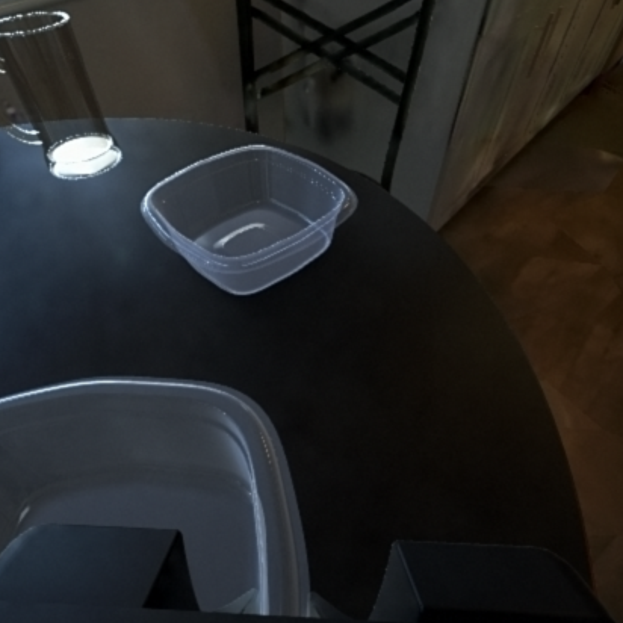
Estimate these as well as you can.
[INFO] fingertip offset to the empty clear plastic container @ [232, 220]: left by 6.7 centimetres / up by 12.2 centimetres / forward by 37.3 centimetres
